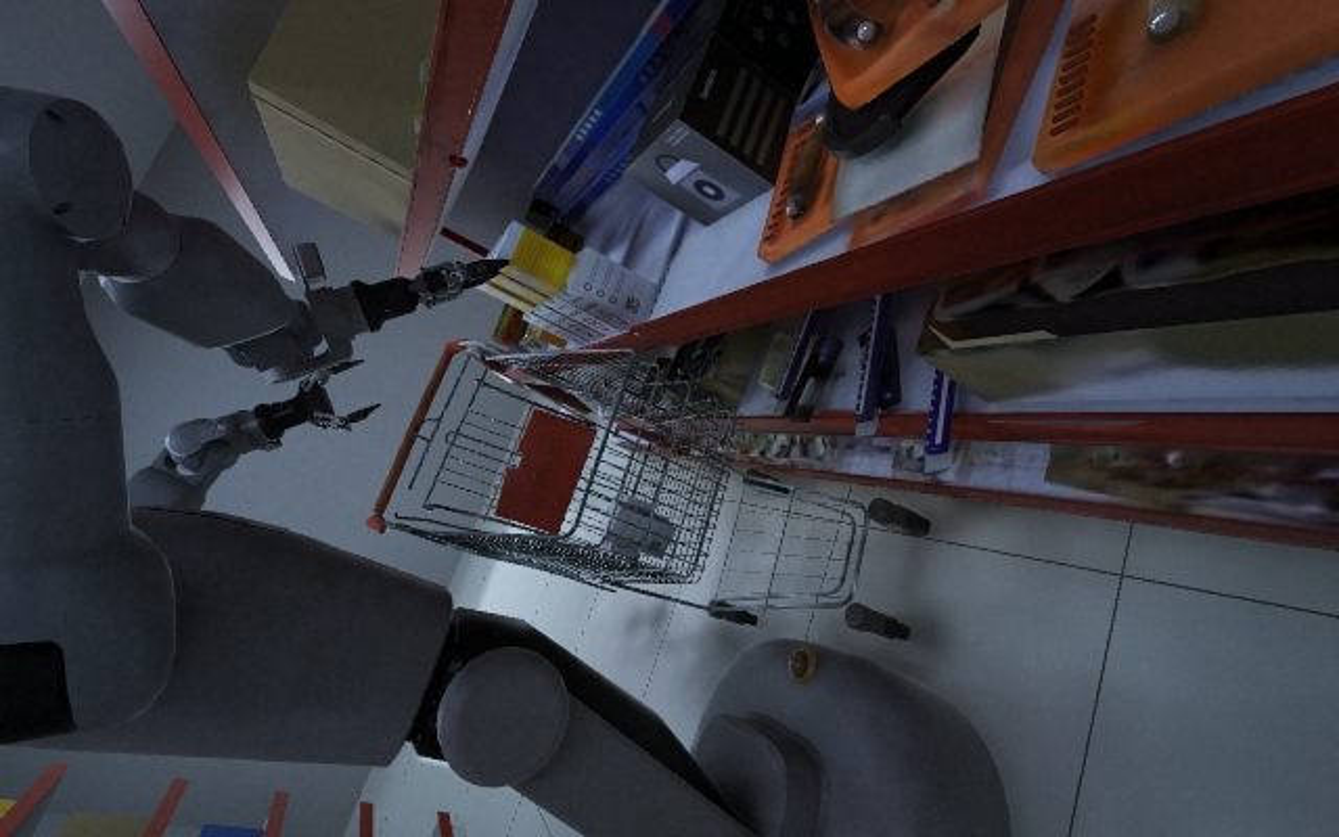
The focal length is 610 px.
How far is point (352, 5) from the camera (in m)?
0.899
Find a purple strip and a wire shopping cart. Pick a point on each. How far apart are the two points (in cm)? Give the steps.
Purple strip: at (871, 415), depth ≈ 82.5 cm
Wire shopping cart: at (542, 490), depth ≈ 134.8 cm
Difference in the image plane ≈ 58.0 cm
Depth difference = 134.8 − 82.5 = 52.3 cm
Straight-line distance = √(difference in the image plane² + depth difference²) = √(58.0² + 52.3²) = 78.1 cm
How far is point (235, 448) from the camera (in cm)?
105.2
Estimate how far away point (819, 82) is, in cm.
60.6
